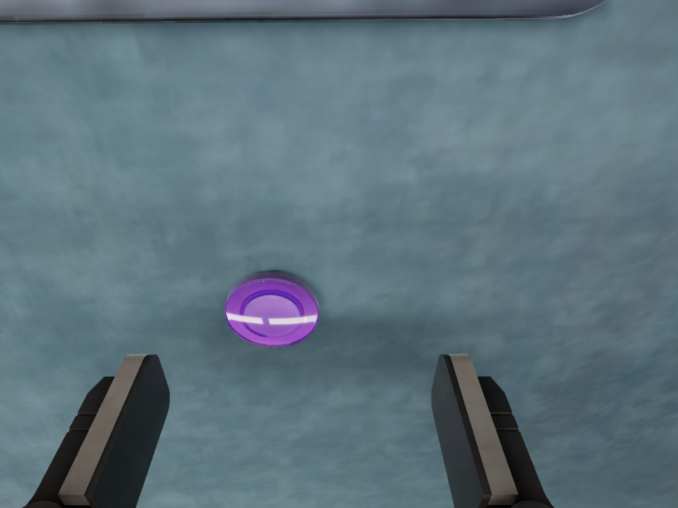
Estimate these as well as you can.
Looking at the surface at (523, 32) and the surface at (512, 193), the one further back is the surface at (512, 193).
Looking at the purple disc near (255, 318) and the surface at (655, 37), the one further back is the purple disc near (255, 318).
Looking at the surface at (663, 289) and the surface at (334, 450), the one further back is the surface at (334, 450).
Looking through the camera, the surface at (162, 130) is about 4.4 inches away.
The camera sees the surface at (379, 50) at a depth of 4.0 inches.
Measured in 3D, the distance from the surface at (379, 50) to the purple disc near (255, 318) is 3.4 inches.
